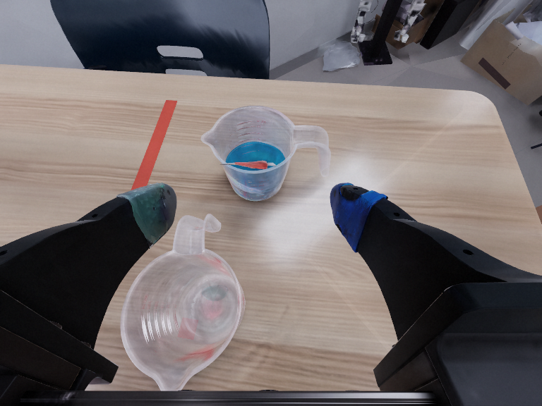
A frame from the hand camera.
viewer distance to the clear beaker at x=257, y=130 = 28 centimeters
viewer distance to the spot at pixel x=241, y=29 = 45 centimeters
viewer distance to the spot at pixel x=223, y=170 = 32 centimeters
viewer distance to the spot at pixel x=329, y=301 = 25 centimeters
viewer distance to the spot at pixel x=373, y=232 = 9 centimeters
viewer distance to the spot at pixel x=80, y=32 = 48 centimeters
